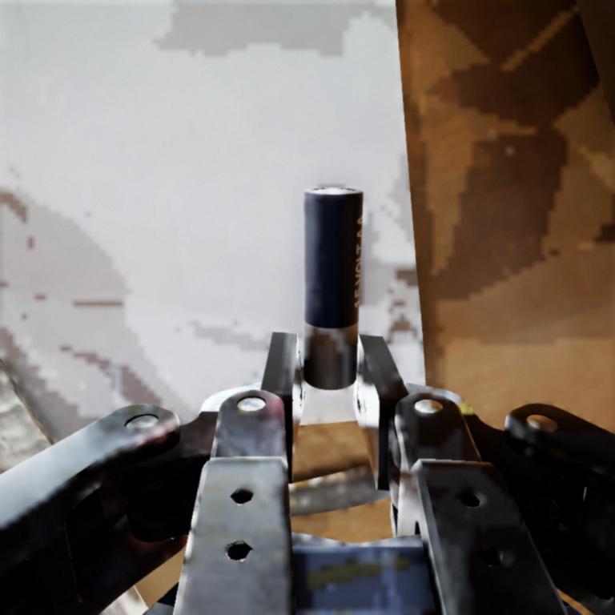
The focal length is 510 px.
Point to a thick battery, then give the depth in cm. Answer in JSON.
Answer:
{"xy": [327, 351], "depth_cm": 12.6}

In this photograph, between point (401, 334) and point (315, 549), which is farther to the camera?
point (401, 334)

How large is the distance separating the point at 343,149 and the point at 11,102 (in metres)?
0.096

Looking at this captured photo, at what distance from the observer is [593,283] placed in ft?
0.518

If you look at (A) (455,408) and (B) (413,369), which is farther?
(B) (413,369)

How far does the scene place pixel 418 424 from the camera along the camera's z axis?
0.289 ft

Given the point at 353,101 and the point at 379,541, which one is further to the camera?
the point at 353,101

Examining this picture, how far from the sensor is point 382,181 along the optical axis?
149mm

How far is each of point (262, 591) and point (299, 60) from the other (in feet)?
0.436

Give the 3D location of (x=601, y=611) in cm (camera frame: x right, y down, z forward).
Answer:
(4.6, 4.8, 8.0)

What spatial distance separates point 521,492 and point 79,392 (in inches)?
5.56

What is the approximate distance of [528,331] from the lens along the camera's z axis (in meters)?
0.163

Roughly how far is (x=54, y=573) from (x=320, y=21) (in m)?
0.139

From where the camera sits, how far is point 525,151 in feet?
0.487

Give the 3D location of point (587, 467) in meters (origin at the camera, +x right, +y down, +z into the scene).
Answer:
(0.043, 0.024, 0.078)

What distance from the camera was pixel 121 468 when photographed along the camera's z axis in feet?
0.264

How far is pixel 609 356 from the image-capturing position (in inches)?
6.45

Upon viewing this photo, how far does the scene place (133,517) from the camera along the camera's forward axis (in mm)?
89
